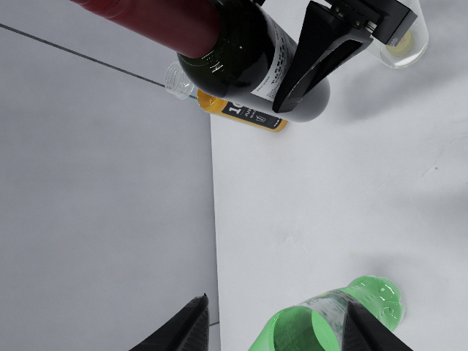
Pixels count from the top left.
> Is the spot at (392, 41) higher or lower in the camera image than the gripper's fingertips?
higher
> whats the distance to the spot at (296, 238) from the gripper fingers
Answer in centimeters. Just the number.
31.7
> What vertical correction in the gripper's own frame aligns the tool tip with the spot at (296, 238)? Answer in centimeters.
8.5 down
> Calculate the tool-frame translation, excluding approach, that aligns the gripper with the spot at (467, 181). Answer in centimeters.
19.2 to the right; 1.8 up
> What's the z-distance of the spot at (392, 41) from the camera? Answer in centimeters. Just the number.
16.2
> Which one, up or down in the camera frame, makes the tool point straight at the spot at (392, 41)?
up
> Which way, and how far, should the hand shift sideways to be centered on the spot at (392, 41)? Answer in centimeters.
6.2 to the right
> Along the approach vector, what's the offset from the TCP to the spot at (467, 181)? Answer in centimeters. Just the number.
19.6
